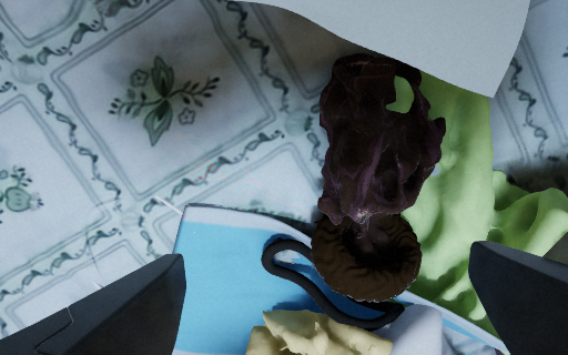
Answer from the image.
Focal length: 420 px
[INFO] the dark crumpled cloth located at (364, 189) fingertip range: 58 millimetres
[INFO] left or right from the fingertips to the point at (185, 250): left
[INFO] alignment offset from the gripper axis to the brown hair tie: right: 14 millimetres and down: 40 millimetres
[INFO] horizontal and vertical TCP correction for the face mask located at (427, 325): right: 57 millimetres and down: 69 millimetres
[INFO] the point at (117, 82) vertical alignment error from the gripper axis, hand camera: up: 40 millimetres
[INFO] gripper line-up move for the point at (373, 279): right: 30 millimetres and down: 42 millimetres
[INFO] the point at (117, 82) side relative to gripper (left/right): left
